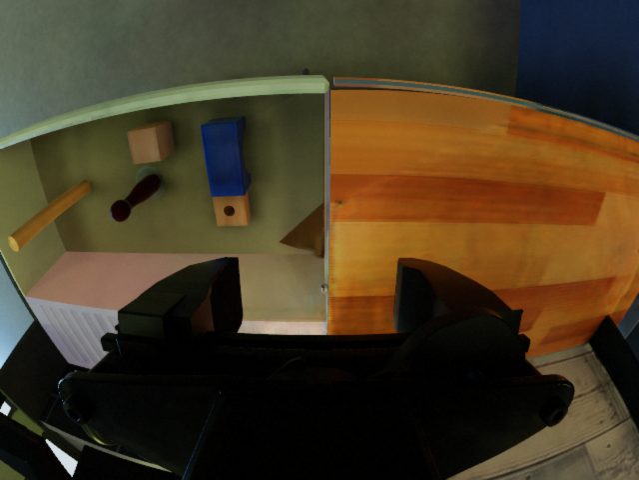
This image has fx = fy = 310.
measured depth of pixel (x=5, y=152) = 19.4 cm
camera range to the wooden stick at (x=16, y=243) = 16.2 cm
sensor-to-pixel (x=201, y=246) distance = 30.3 cm
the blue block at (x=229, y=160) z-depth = 22.6 cm
